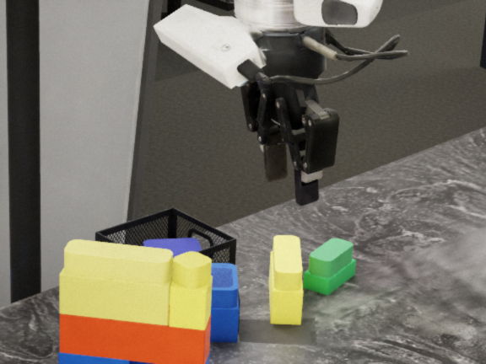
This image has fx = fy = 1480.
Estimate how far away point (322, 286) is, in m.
1.587
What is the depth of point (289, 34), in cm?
129.5
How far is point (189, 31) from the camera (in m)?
1.292
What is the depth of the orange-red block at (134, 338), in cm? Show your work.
Actual size ~ 13.1 cm
Edges: (59, 338), (209, 339)
Size in the image = sqrt((209 - 59)**2 + (339 - 338)**2) = 150 px
Distance = focal length * actual size / size in the image = 1480 * 13.1 / 150 = 129.3 cm
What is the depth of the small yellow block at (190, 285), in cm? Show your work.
Actual size ~ 6.6 cm
Edges: (188, 328), (193, 251)
Size in the image = sqrt((193 - 188)**2 + (328 - 251)**2) = 77 px
Distance = focal length * actual size / size in the image = 1480 * 6.6 / 77 = 126.9 cm
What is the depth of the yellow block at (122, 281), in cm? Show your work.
Actual size ~ 9.6 cm
Edges: (59, 275), (170, 287)
Size in the image = sqrt((170 - 59)**2 + (287 - 275)**2) = 112 px
Distance = focal length * actual size / size in the image = 1480 * 9.6 / 112 = 126.9 cm
